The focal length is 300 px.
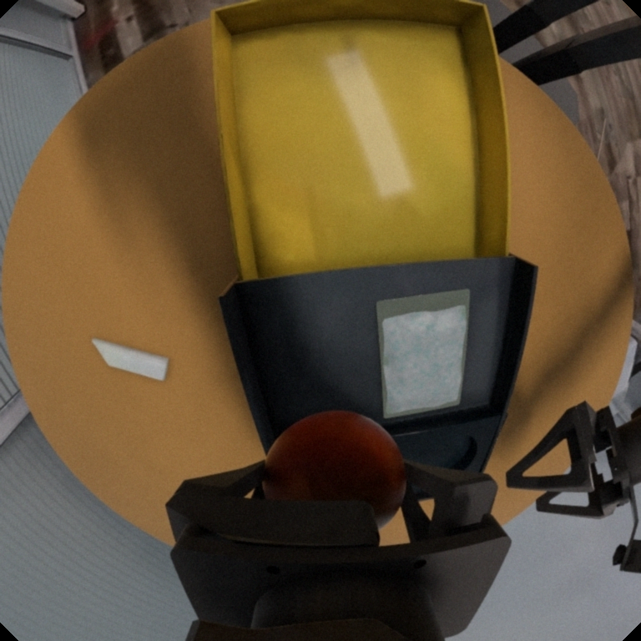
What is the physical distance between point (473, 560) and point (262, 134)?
265 mm

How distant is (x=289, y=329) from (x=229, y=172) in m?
0.113

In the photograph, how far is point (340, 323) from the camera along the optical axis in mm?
203

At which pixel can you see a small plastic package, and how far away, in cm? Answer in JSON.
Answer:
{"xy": [431, 361], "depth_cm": 20.6}

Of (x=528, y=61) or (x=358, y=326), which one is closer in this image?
(x=358, y=326)

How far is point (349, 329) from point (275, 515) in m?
0.139

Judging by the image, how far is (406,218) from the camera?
22.3 cm

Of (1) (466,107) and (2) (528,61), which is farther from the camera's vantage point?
(2) (528,61)

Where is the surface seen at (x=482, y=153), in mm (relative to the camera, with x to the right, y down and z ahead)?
(128, -132, 191)

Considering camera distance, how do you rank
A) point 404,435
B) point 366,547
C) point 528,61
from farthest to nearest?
point 528,61 → point 404,435 → point 366,547

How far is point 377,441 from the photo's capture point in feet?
0.457

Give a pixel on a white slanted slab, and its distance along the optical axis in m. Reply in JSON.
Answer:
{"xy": [152, 370], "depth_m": 0.285}

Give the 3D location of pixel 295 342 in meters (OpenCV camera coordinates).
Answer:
(-0.017, 0.015, 0.209)

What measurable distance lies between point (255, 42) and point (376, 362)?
268mm

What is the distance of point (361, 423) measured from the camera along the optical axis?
0.489 ft

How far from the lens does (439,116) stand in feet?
0.612

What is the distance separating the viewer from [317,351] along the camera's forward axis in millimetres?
213

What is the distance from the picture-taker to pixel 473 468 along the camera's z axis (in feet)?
0.825

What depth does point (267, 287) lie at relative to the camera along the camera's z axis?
19.2cm
